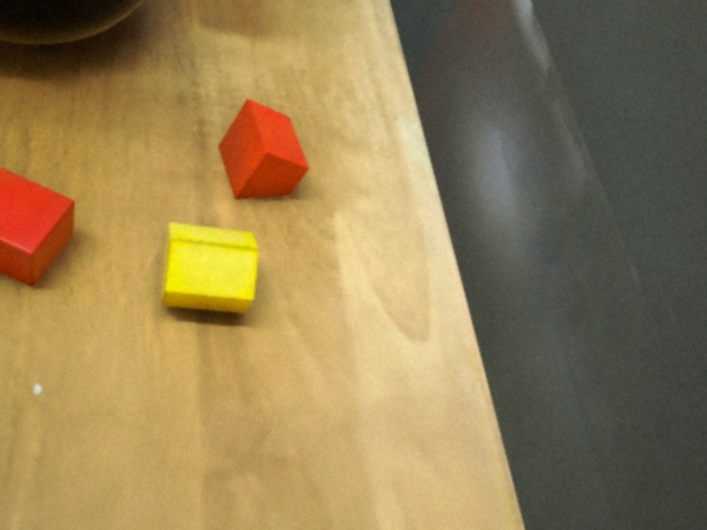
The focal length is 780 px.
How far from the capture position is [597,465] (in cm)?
73.9

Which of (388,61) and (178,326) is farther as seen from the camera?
(388,61)

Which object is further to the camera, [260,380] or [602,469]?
[602,469]

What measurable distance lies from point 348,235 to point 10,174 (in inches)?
6.92

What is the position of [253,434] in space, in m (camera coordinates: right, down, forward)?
(-0.045, 0.076, 0.351)

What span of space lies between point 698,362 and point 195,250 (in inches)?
18.05

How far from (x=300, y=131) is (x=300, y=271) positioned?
0.343ft

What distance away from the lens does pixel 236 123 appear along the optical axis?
42.7cm

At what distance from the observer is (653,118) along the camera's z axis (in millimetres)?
726

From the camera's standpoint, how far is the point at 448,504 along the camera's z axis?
35.9cm

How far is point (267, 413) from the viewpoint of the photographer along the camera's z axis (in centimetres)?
35.8

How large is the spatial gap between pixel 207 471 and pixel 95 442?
0.159ft

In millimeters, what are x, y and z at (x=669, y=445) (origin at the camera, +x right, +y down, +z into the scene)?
(265, 152, 653)

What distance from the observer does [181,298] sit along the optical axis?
1.186 ft

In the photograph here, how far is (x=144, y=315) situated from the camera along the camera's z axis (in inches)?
14.51

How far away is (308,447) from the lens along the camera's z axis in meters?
0.35

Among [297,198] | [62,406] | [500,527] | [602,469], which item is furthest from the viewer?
[602,469]
